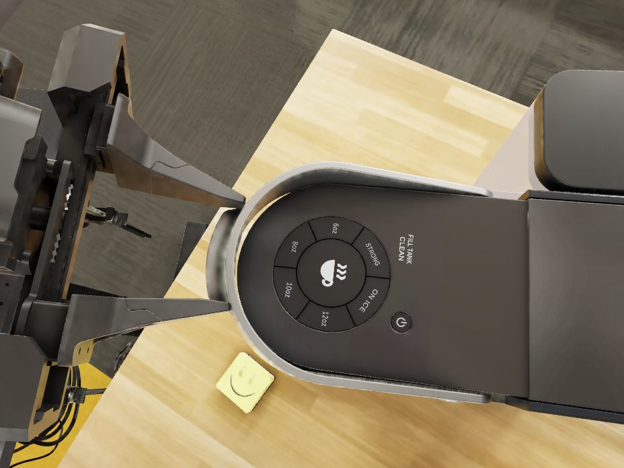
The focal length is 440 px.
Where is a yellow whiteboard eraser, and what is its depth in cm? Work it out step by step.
Location: (240, 384)
Edges: (231, 400), (260, 363)
Size in pixels = √((260 − 231)² + (400 − 363)²) = 47 px
Physical size ≈ 5.4 cm
Distance = focal length × physical size ÷ size in pixels = 440 × 5.4 ÷ 47 = 50.6 cm
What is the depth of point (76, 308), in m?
0.18
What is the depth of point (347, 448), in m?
0.51
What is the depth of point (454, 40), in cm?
145.4
